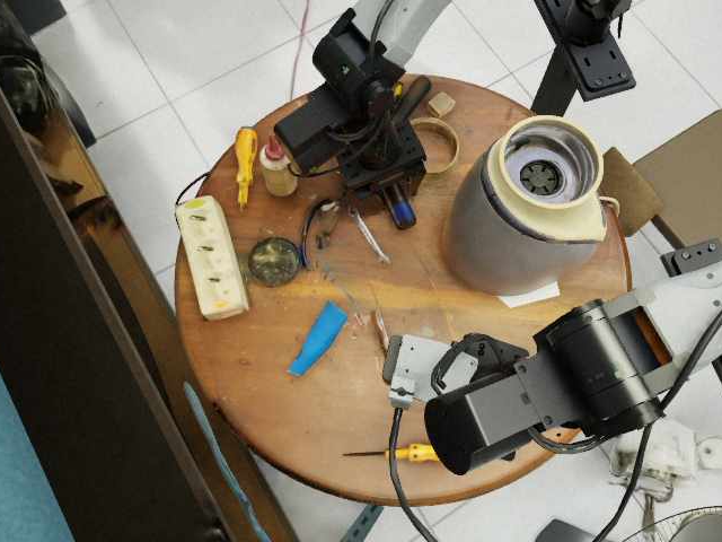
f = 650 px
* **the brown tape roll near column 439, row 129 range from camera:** 36.0 inches
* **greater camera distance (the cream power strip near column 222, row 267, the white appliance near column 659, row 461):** The white appliance
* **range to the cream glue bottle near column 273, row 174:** 32.9 inches
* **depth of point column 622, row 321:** 16.6 inches
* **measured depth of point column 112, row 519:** 28.5 inches
